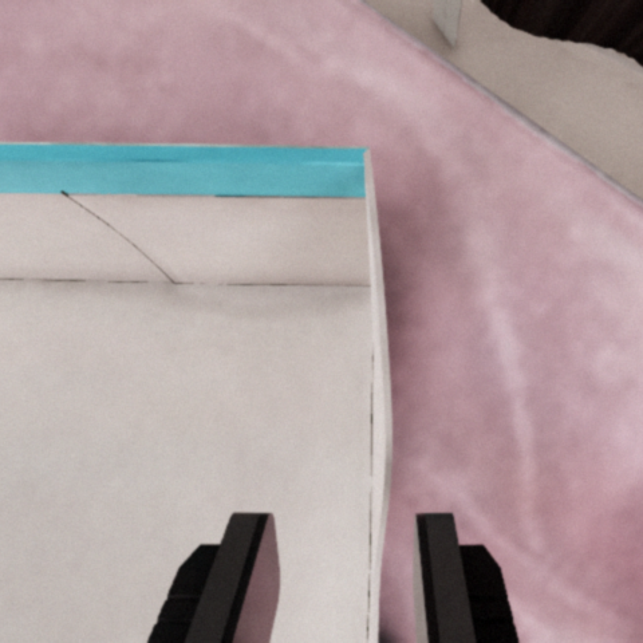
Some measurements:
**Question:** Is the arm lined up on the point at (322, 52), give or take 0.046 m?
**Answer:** No.

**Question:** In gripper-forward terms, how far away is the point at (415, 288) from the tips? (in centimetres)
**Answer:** The along-axis distance from the fingertips to the point at (415, 288) works out to 16.9 cm.

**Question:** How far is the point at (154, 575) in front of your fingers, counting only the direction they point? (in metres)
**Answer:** Ignoring sideways offset, the point at (154, 575) is ahead of the fingertips along the approach axis by 0.071 m.

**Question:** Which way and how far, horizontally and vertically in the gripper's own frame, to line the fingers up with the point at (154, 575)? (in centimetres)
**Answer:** The sideways and vertical offset from the gripper's axis to the point at (154, 575) is 7.4 cm to the left and 8.2 cm down.

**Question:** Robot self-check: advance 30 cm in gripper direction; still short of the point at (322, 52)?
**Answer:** No.

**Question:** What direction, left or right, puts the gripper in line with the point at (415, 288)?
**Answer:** To line up with the point at (415, 288), the gripper must shift right.

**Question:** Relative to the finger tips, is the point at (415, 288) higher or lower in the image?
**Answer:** In the image, the point at (415, 288) appears higher than the finger tips.

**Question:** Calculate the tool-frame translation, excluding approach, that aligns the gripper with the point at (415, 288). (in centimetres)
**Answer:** Aligning the claw with the point at (415, 288) in the gripper frame takes 2.1 cm to the right and 1.2 cm down.

